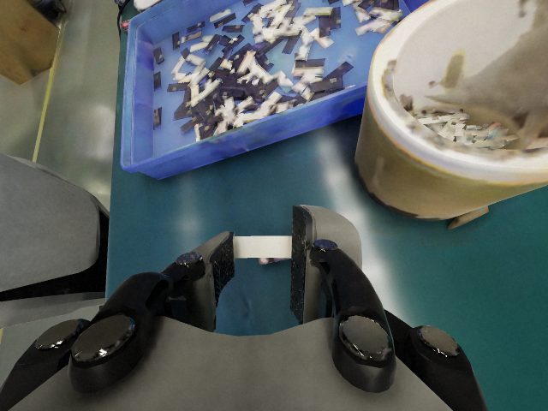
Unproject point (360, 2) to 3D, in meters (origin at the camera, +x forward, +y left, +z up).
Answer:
(0.224, -0.097, 0.229)

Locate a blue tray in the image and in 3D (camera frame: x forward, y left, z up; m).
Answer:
[168,16], at (0.285, 0.152, 0.271)

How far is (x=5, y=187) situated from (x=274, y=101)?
32.8 cm

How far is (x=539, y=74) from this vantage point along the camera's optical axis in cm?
11.1

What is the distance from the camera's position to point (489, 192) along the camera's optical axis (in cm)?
9.6

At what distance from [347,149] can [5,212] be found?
0.383m

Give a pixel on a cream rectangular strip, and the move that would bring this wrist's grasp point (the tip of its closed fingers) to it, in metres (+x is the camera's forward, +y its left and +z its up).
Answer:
(264, 77), offset (0.112, 0.006, 0.171)

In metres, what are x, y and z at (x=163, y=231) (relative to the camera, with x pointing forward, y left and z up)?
(0.231, 0.129, -0.030)

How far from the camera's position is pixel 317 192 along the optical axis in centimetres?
19.4

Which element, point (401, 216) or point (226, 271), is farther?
point (401, 216)

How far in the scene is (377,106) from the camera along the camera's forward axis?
0.101 m

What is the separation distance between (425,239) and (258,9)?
339 mm

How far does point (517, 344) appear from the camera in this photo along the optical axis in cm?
13.2

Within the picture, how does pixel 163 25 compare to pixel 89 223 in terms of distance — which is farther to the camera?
pixel 89 223

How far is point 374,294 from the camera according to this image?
0.042m

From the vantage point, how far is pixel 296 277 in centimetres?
9.7

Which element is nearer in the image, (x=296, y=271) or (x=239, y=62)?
(x=296, y=271)

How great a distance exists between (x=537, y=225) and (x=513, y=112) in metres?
0.085

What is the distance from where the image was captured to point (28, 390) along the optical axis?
35mm

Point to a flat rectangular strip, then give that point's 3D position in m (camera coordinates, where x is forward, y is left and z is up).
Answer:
[380,14], at (0.210, -0.113, 0.202)
